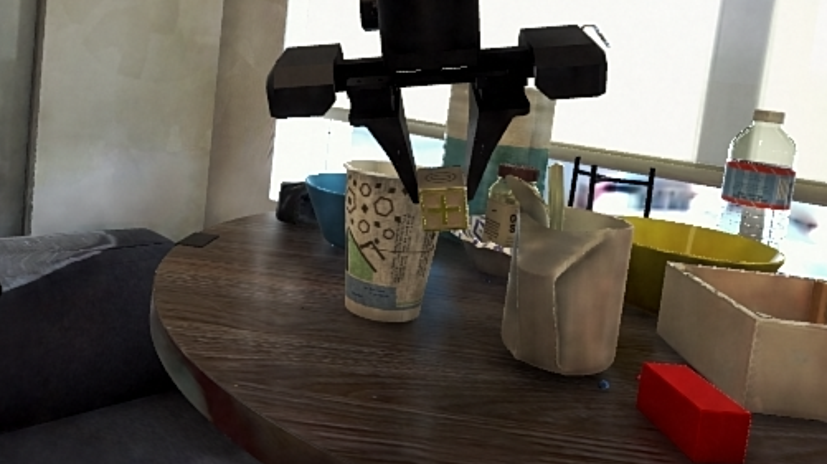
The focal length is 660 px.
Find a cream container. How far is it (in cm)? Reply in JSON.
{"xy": [571, 271], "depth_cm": 43.2}
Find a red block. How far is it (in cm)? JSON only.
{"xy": [661, 390], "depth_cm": 38.4}
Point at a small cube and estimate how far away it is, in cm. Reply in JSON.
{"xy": [448, 215], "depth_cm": 40.5}
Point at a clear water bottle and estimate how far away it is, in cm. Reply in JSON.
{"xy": [753, 210], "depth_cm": 66.5}
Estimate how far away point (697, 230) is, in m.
0.699
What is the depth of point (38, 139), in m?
1.821
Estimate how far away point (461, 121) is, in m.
0.793
